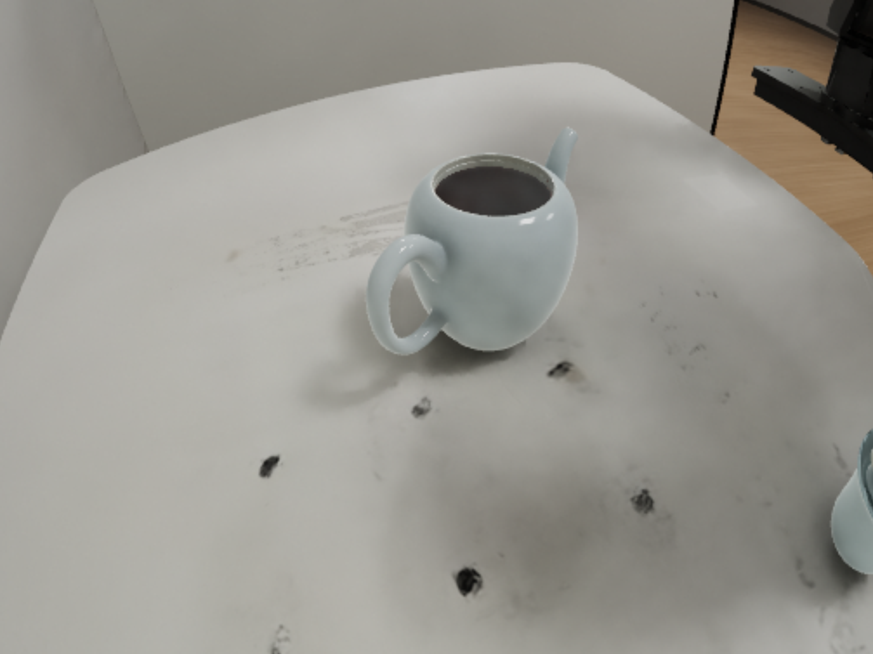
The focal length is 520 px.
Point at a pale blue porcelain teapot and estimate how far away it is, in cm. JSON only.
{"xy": [514, 235], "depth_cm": 17.1}
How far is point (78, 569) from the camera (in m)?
0.18
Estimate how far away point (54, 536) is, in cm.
19.0
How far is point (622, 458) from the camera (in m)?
0.19
